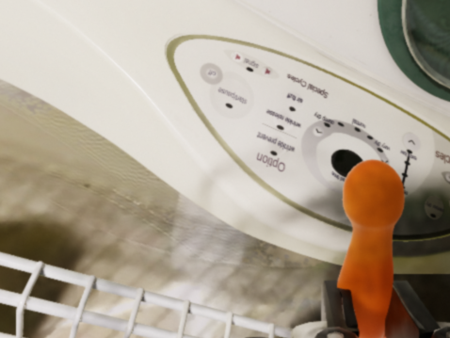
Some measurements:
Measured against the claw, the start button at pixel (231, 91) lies left.
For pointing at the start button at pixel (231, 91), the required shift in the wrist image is up.
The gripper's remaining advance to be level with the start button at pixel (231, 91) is 10.1 in.
